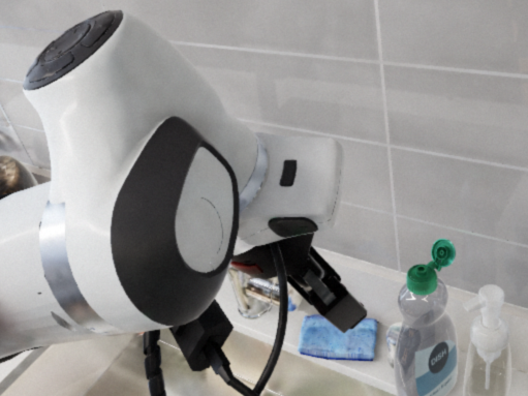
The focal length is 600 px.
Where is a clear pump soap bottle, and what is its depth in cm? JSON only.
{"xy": [488, 391], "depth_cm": 71.1}
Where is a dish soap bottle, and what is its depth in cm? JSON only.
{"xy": [437, 367], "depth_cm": 71.3}
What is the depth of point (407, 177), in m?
0.695
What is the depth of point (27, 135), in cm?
116.0
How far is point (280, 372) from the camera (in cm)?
96.2
